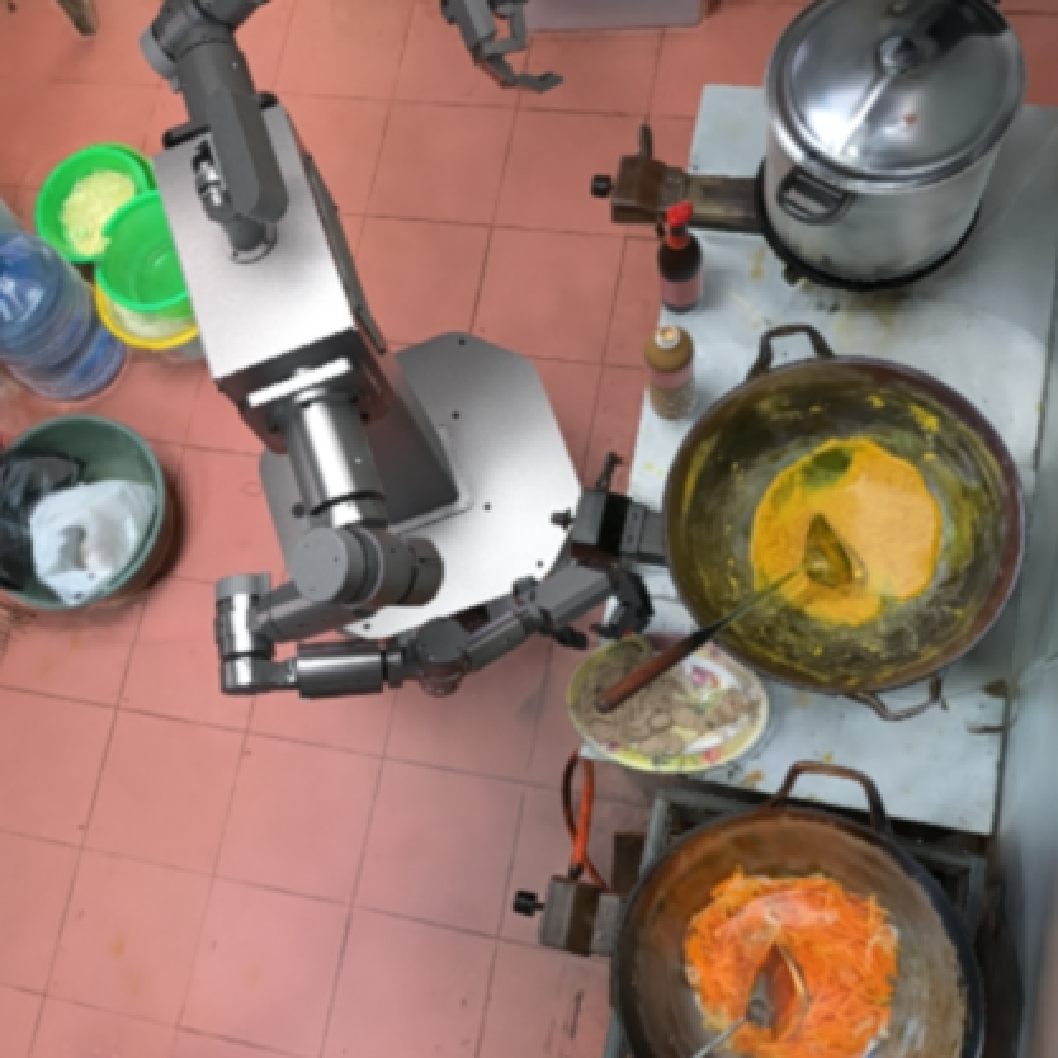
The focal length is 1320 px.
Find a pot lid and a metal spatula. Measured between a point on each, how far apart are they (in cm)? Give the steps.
Pot lid: at (848, 77), depth ~ 176.9 cm
Metal spatula: at (770, 975), depth ~ 173.8 cm
Offset in the image plane ~ 120.4 cm
Depth offset = 176.9 - 173.8 = 3.1 cm
Total distance = sqrt(offset in the image plane**2 + depth offset**2) = sqrt(120.4**2 + 3.1**2) = 120.4 cm
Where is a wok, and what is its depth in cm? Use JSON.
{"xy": [795, 846], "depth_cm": 175.9}
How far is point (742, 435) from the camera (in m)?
1.940
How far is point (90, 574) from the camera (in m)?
2.776
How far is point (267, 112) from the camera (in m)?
1.571
